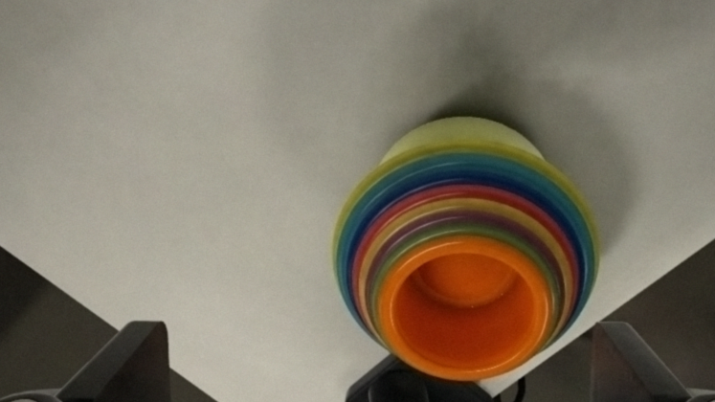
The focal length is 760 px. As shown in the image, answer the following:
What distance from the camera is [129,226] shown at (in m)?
0.306

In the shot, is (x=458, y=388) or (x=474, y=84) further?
(x=458, y=388)

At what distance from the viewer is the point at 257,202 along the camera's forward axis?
11.61 inches

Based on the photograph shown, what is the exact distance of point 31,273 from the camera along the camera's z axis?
43.19 inches

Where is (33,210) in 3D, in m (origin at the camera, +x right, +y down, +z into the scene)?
(-0.128, 0.004, 0.308)

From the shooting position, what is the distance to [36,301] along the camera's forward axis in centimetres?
111.9

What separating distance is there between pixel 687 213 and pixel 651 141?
0.111 ft

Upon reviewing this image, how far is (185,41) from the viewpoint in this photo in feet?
0.879

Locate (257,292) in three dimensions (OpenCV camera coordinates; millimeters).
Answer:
(-41, 37, 315)

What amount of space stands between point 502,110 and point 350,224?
0.073 m

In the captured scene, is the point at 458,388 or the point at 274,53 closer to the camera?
the point at 274,53

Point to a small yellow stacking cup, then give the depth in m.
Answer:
[568,279], 0.222 m

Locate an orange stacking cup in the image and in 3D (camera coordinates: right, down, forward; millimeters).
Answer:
[438,295], at (27, 31, 251)

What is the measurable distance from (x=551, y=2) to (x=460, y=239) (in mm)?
93

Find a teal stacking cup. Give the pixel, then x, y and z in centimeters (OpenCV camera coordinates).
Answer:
(477,161), at (3.5, -1.2, 22.1)

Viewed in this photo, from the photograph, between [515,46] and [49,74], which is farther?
[49,74]

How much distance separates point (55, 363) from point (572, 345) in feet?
2.517

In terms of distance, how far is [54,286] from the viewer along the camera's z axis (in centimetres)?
110.4

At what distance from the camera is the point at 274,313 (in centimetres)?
31.9

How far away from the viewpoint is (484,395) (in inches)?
12.62
